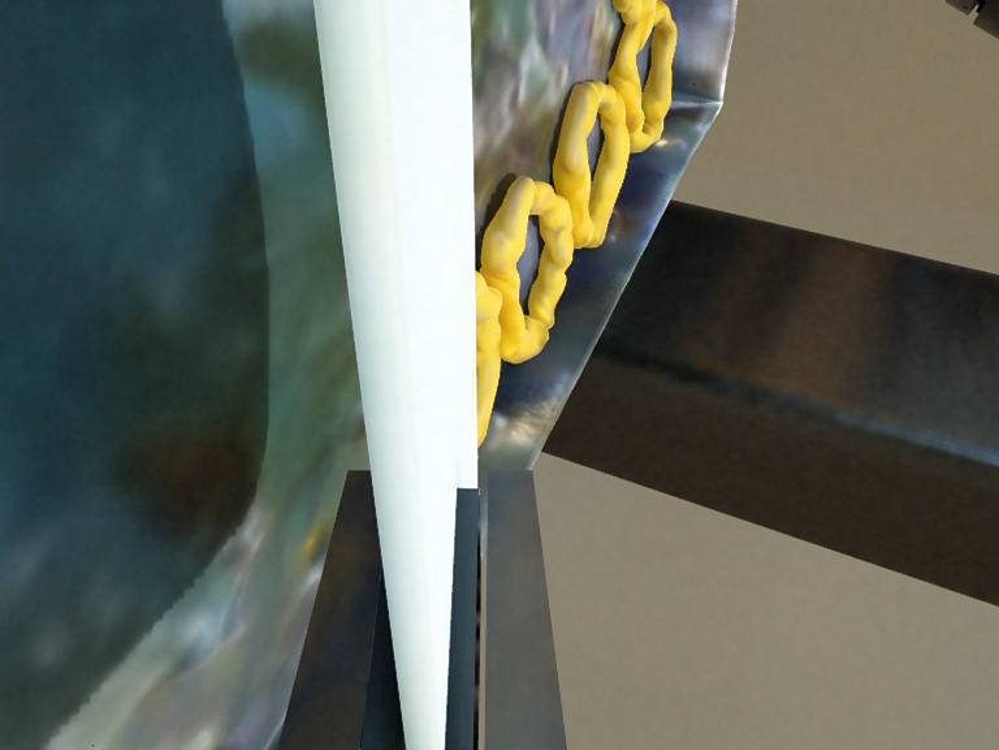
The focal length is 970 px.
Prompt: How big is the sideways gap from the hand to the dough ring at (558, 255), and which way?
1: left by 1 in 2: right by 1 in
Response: 2

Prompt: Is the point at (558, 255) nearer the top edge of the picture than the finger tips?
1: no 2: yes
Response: 2

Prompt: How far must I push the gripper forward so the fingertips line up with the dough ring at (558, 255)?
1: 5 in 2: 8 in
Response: 2

